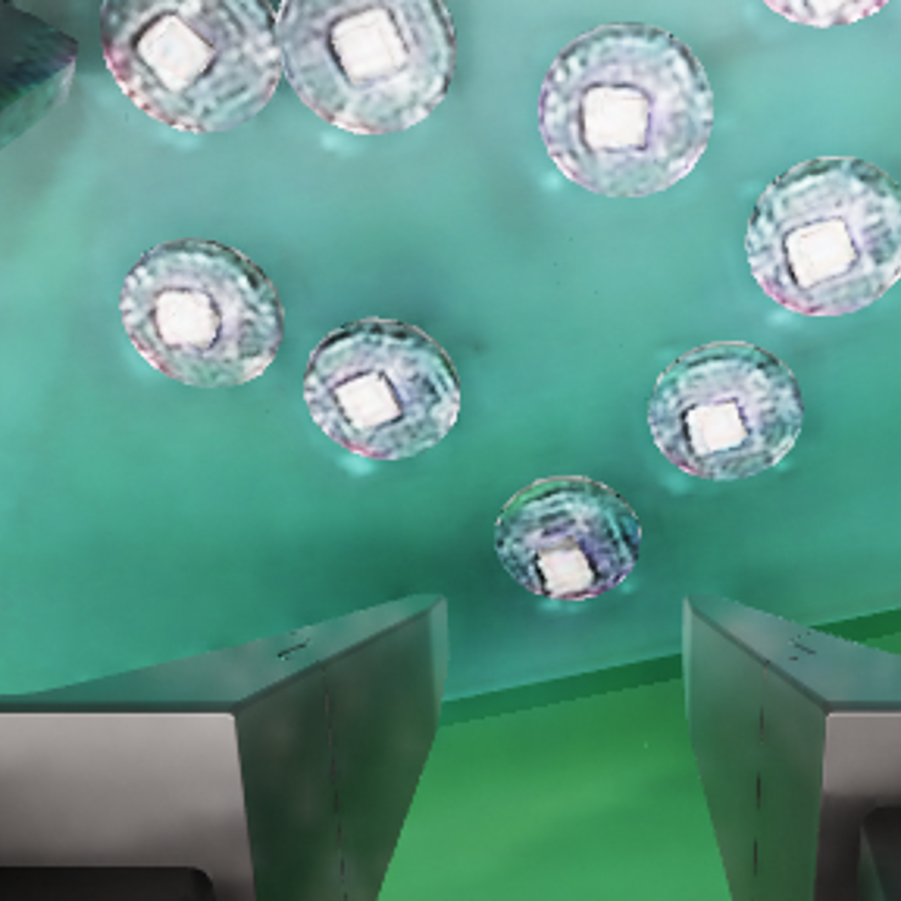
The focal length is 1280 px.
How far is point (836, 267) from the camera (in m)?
0.165
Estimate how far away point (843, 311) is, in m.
0.168
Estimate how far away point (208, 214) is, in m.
0.164
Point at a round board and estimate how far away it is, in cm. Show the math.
Position in the image: (564, 524)
Edge pixels: (497, 523), (638, 551)
Apparent size = √((638 - 497)² + (551 - 523)²) = 144 px
Physical size ≈ 2.1 cm
Distance from the camera = focal length · physical size / apparent size = 1280 · 2.1 / 144 = 18.7 cm
